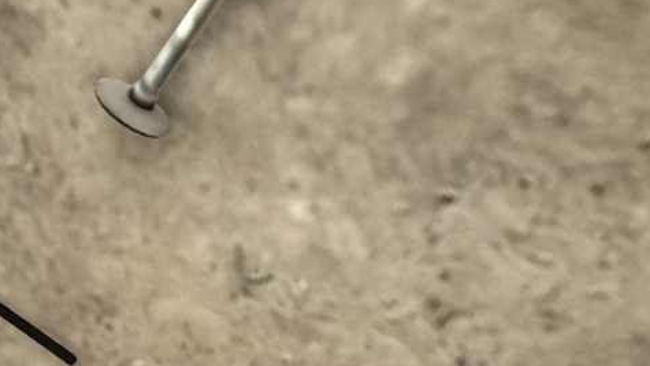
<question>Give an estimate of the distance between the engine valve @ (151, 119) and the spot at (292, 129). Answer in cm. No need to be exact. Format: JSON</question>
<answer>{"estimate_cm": 6}</answer>
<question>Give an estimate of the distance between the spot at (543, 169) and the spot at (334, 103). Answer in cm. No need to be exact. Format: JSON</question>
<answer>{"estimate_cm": 8}</answer>
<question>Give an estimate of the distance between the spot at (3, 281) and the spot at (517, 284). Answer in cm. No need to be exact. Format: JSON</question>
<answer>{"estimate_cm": 25}</answer>
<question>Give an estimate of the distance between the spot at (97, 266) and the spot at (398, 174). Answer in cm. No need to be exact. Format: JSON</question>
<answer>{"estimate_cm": 16}</answer>
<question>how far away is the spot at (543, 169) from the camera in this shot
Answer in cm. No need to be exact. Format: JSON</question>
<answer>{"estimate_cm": 27}</answer>
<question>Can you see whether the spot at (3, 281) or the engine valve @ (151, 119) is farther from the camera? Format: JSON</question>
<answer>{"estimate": "spot at (3, 281)"}</answer>
